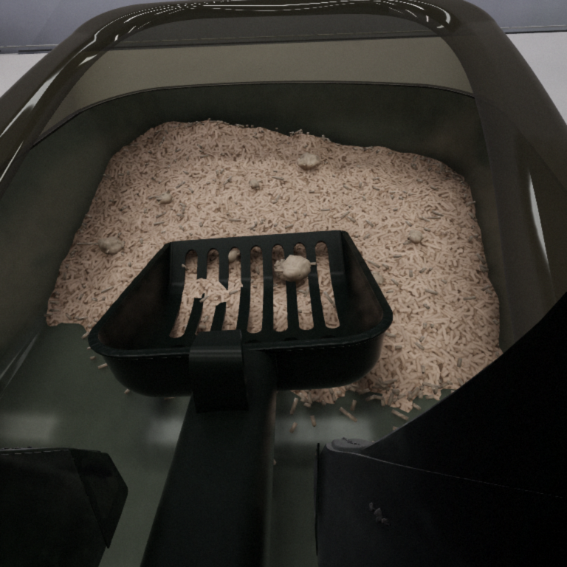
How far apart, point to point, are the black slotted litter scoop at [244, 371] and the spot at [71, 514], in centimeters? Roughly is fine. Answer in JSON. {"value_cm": 4}
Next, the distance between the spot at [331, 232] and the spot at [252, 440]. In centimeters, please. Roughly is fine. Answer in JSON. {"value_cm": 15}
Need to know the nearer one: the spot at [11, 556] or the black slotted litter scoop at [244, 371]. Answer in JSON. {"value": "spot at [11, 556]"}
